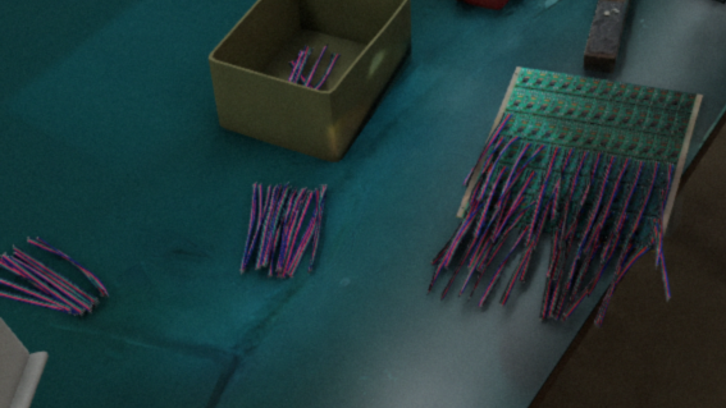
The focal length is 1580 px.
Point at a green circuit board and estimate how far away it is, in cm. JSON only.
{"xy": [612, 145], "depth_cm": 132.9}
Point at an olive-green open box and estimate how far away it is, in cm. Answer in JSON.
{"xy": [332, 12], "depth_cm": 143.1}
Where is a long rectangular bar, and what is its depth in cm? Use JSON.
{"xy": [611, 30], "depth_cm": 141.4}
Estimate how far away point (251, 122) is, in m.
1.345
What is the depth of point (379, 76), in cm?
136.1
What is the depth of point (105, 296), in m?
1.231
